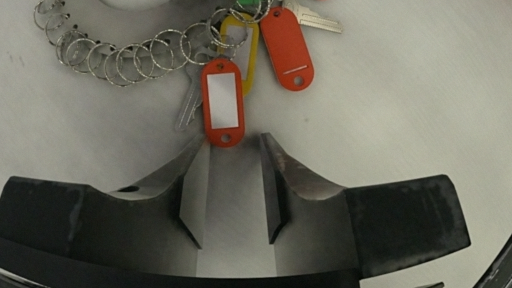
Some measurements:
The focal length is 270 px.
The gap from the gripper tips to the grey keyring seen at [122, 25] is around 0.089 meters.
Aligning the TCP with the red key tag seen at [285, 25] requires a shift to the right.
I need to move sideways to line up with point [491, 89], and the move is 0.210 meters right.
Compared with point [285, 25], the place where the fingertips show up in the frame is lower.
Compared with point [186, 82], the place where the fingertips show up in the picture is lower.
